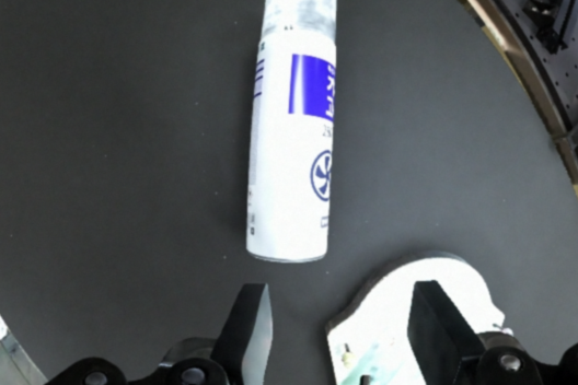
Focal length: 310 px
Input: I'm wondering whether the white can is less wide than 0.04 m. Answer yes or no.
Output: No.
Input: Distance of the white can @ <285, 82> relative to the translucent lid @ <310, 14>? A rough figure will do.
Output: 0.06 m.
